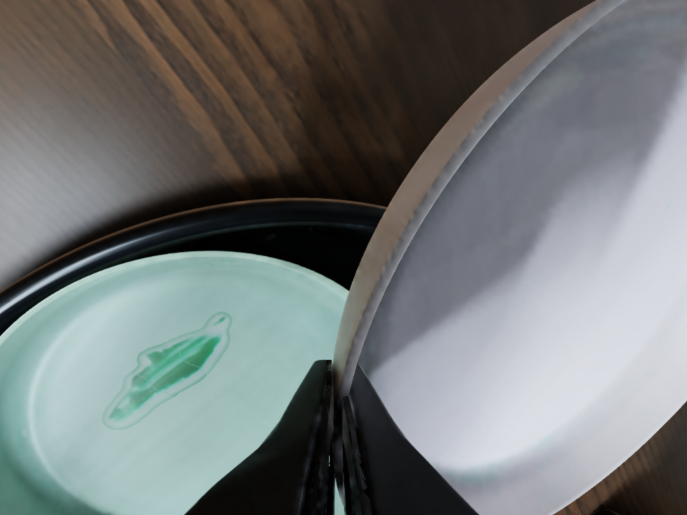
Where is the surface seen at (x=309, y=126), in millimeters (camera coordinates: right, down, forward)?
(-14, -54, 158)

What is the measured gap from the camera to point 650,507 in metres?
0.355

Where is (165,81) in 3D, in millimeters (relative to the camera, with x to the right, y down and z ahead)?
(-64, -64, 140)

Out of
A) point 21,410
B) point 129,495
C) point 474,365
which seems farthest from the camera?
point 129,495

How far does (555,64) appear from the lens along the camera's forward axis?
0.085m

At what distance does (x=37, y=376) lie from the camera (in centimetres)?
15.9

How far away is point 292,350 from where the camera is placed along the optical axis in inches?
7.32

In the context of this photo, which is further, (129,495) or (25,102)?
(129,495)

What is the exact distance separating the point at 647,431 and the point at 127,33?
25.8 centimetres

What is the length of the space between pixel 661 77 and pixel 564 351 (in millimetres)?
91

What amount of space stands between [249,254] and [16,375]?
0.108 m

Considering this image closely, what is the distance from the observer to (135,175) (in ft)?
0.486

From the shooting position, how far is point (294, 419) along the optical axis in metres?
0.063

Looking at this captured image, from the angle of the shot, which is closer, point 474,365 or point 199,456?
point 474,365

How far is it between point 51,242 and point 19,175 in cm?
2.6

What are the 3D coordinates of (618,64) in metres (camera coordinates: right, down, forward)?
(0.065, -0.046, 0.092)

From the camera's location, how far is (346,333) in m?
0.075

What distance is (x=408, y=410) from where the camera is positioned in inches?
4.57

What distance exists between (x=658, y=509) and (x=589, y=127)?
1.462 ft

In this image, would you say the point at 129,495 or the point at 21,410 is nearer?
the point at 21,410

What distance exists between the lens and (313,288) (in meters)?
0.177

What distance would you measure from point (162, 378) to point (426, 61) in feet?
0.589

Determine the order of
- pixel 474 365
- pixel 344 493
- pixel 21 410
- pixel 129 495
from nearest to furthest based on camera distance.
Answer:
pixel 344 493 → pixel 474 365 → pixel 21 410 → pixel 129 495
